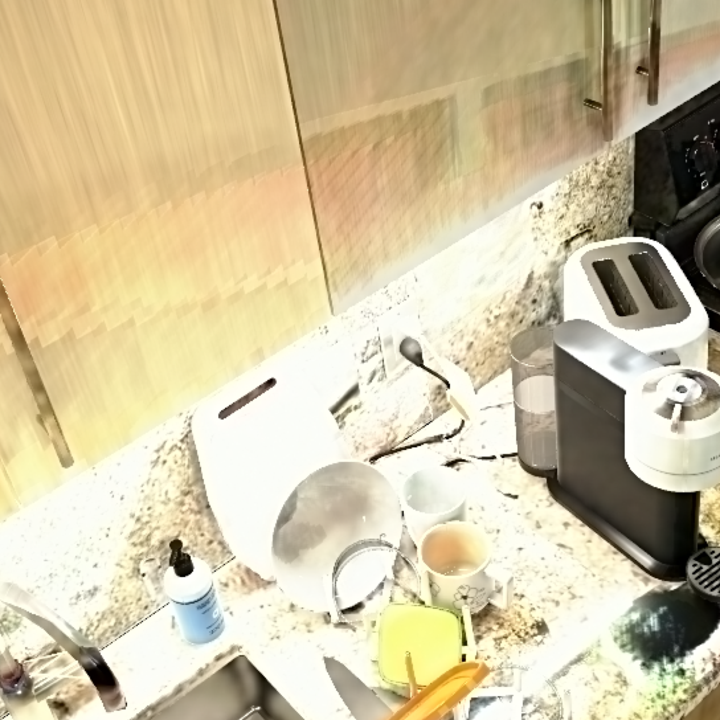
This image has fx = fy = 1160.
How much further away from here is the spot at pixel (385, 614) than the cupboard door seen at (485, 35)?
39cm
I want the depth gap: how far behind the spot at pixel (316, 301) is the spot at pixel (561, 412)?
47cm
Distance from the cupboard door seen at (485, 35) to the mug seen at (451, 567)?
80cm
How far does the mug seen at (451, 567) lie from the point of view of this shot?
167cm
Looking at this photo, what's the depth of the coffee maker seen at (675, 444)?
142cm
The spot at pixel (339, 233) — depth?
116cm
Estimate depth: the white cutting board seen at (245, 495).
163cm
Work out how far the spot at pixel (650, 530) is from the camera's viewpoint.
160cm
